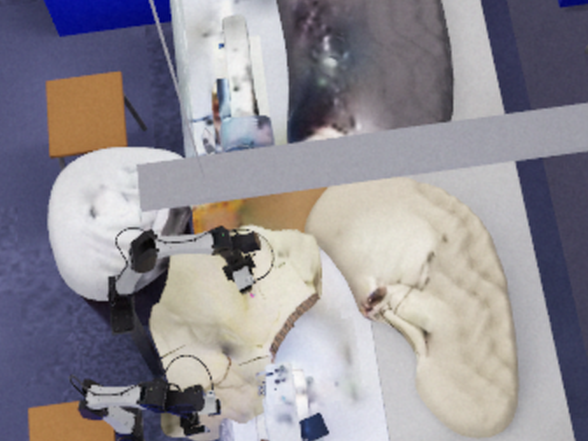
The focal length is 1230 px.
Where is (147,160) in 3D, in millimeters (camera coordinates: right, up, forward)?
(-518, 214, 4401)

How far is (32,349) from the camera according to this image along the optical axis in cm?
492.2

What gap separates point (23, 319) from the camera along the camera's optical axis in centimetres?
497.7

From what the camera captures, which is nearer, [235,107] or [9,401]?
[235,107]

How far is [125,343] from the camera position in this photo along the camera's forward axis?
16.094ft

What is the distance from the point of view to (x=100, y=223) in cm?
429.6

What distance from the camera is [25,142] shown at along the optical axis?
17.426 ft

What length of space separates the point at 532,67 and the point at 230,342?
6.991 feet

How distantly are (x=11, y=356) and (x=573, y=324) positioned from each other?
7.305 feet

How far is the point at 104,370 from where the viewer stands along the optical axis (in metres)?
4.87

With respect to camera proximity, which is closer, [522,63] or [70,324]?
[70,324]

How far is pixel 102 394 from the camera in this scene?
11.565 ft

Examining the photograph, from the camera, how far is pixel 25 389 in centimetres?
485.4

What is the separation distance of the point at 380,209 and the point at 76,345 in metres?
1.50

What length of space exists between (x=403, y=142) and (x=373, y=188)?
1.35 meters

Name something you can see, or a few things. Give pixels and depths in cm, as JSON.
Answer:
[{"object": "sewing machine", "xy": [286, 392], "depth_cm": 377.6}]

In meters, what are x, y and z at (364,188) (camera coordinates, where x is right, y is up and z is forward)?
(0.240, 0.110, 4.181)

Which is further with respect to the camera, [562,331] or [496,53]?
[496,53]
